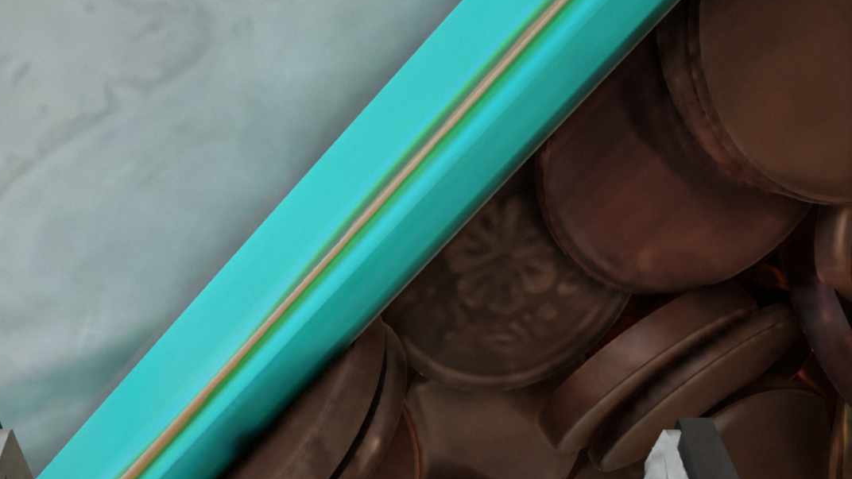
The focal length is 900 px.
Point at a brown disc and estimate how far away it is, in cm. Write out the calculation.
Position in the image: (714, 357)
Opposite edges: (589, 459), (796, 313)
Apparent size = √((796 - 589)² + (459 - 313)²) = 253 px
True size ≈ 7.4 cm
Depth = focal length × true size / apparent size = 900 × 7.4 / 253 = 26.3 cm
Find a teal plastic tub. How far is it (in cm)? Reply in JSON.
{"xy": [513, 84], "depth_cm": 18.5}
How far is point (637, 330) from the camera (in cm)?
24.2
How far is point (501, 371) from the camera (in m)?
0.258
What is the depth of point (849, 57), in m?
0.204
